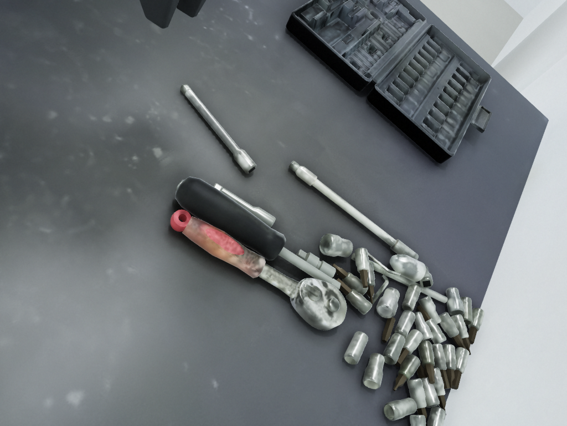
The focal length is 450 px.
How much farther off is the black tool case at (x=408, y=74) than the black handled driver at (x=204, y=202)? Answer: The black tool case at (x=408, y=74) sits 24.6 centimetres further back.
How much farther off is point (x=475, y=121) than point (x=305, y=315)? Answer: Point (x=475, y=121) sits 22.7 centimetres further back.
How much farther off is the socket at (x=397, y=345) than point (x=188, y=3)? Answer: The socket at (x=397, y=345) sits 9.0 centimetres further back.
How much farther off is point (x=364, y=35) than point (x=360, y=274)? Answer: Point (x=364, y=35) sits 17.4 centimetres further back.
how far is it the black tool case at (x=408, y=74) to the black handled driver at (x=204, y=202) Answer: I'd say 36.5 centimetres.
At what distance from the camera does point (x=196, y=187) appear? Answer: About 31.7 centimetres.
